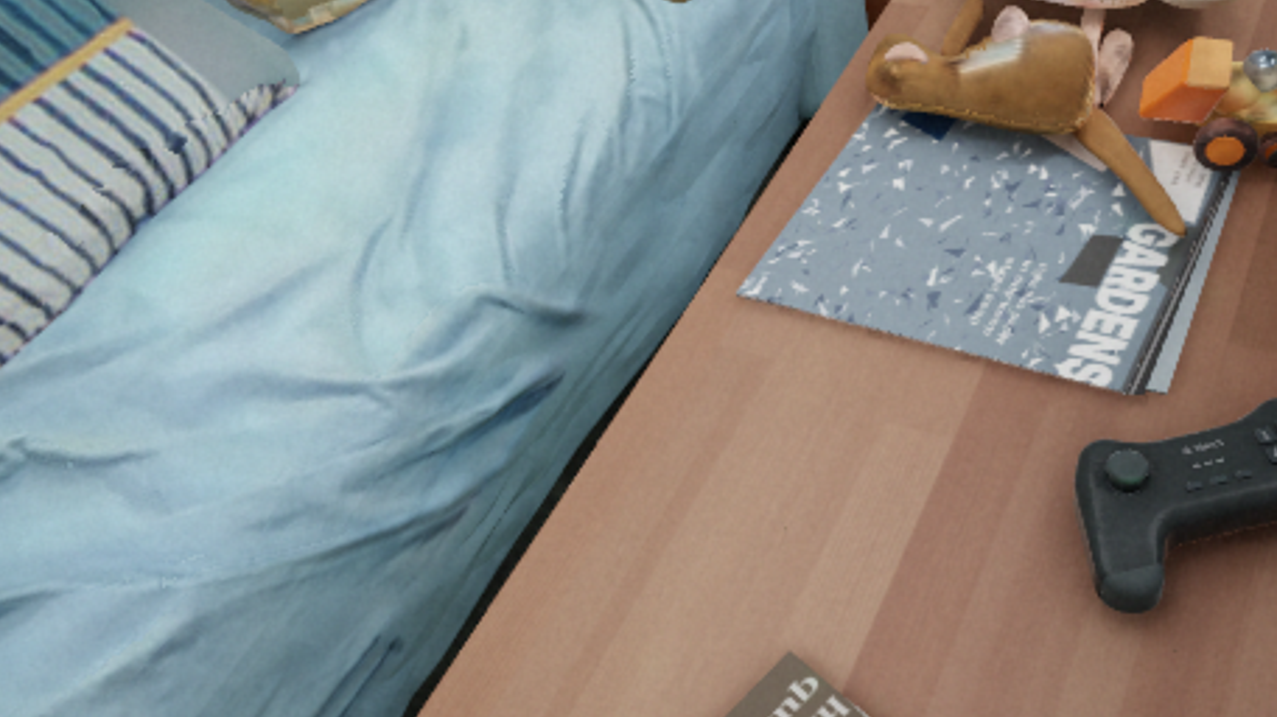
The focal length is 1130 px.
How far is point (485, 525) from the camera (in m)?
1.097
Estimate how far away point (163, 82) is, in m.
1.045
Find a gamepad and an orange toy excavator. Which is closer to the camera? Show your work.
Gamepad: at (1177, 499), depth: about 59.8 cm
Orange toy excavator: at (1230, 138), depth: about 77.7 cm
Compare the depths: 59.8 < 77.7
Closer to the camera: gamepad
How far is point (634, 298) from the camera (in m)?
1.230
